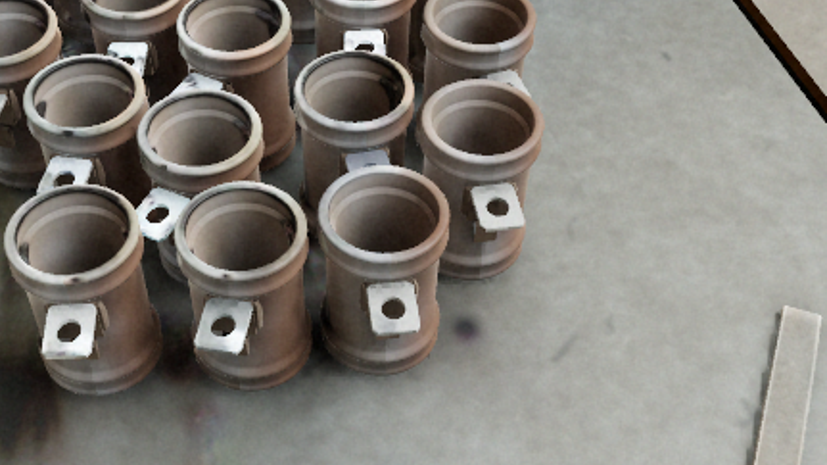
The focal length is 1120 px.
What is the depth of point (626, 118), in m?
0.641
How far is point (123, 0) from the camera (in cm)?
61.5
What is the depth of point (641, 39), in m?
0.682
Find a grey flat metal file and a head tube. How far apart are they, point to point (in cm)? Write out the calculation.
Grey flat metal file: pixel (791, 417), depth ≈ 51.3 cm
Head tube: pixel (79, 239), depth ≈ 51.3 cm
Gap in the image plane ≈ 33.6 cm
Depth gap = 51.3 - 51.3 = 0.0 cm
Total distance = sqrt(gap in the image plane^2 + depth gap^2) = sqrt(33.6^2 + 0.0^2) = 33.6 cm
